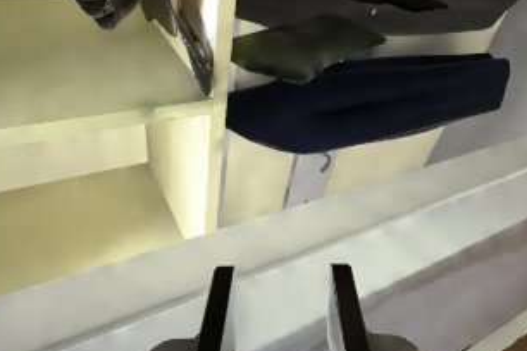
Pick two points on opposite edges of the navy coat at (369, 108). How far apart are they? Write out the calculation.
True span ≈ 18.0 cm
Edges: (361, 58), (376, 142)
Span in pixels = √((376 - 361)² + (142 - 58)²) = 85 px
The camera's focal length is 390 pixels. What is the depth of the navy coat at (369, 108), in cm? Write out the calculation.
Depth = focal length · true span / span in pixels = 390 · 18.0 / 85 = 82.6 cm
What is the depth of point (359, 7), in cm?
69.9
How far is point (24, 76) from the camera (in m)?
0.385
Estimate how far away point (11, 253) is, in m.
0.603
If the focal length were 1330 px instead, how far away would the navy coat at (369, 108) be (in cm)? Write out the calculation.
Depth = focal length · true span / span in pixels = 1330 · 18.0 / 85 = 281.6 cm
